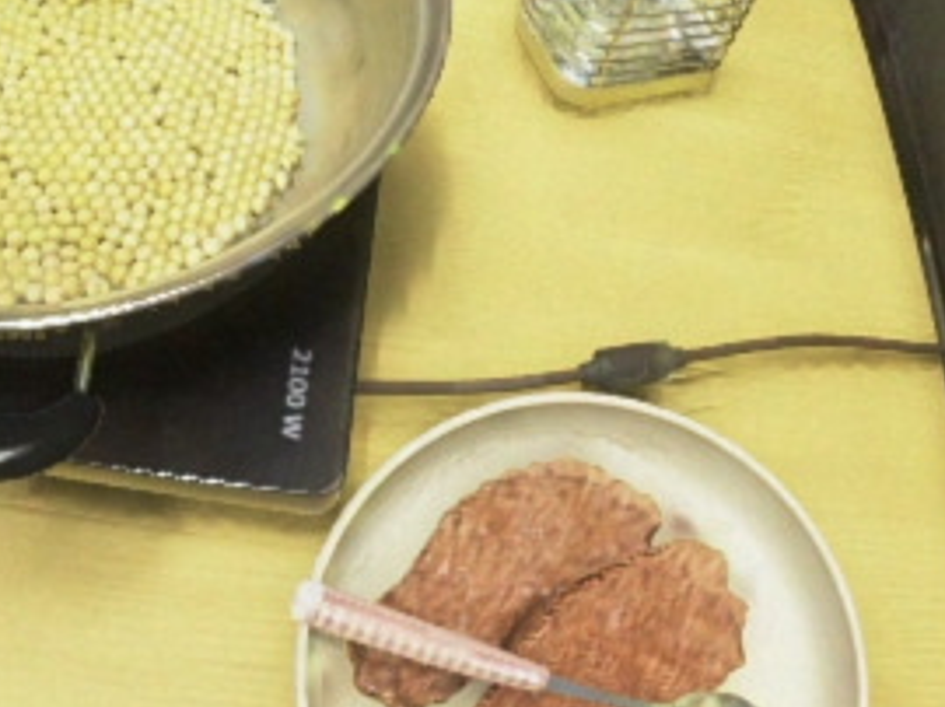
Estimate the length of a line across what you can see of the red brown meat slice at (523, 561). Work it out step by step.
Actual span ≈ 4.9 cm
Edge pixels: (471, 494), (552, 598)
Span in the image = √((552 - 471)² + (598 - 494)²) = 132 px
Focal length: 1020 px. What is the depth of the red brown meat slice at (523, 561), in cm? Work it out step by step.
Depth = focal length · actual span / span in the image = 1020 · 4.9 / 132 = 37.9 cm
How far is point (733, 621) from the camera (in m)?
0.37
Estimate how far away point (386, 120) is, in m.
0.32
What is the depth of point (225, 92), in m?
0.39
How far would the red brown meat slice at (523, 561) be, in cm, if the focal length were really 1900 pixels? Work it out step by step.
Depth = focal length · actual span / span in the image = 1900 · 4.9 / 132 = 70.5 cm
